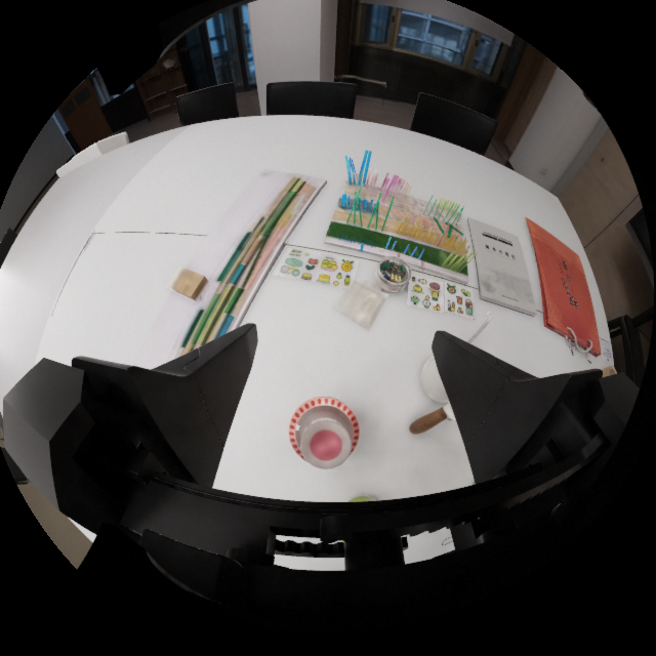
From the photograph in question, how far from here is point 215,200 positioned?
1.662ft

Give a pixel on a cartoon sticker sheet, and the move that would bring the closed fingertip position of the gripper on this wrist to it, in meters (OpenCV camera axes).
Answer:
(334,270), offset (0.003, -0.110, 0.318)

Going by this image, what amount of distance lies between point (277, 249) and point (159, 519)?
0.46 m

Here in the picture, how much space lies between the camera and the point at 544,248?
18.93 inches

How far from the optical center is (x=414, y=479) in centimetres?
30.9

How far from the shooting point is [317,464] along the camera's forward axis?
0.417 feet

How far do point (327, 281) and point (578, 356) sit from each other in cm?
68.0

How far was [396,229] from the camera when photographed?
1.520 feet

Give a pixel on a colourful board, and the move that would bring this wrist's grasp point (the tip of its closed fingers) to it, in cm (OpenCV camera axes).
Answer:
(385, 229), offset (11.1, -21.1, 35.0)

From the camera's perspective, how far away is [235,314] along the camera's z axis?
0.39 metres

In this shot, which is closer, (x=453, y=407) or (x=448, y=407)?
(x=453, y=407)

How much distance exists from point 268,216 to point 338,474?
19.74 inches

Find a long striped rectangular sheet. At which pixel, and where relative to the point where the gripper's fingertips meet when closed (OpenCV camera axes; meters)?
(247, 240), offset (-0.170, -0.180, 0.327)

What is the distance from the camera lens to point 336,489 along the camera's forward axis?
305mm

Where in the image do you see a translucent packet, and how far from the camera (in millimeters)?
(365, 298), 406 millimeters

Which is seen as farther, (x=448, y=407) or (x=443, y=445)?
(x=443, y=445)

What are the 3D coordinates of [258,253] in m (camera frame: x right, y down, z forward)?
(-0.132, -0.142, 0.431)

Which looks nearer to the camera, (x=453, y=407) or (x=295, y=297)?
(x=453, y=407)

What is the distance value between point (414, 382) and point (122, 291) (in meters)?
0.65

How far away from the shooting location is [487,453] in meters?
0.07

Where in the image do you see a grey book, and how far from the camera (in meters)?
[499,270], 0.439 meters

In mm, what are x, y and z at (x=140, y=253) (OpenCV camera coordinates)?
(-466, -185, 451)
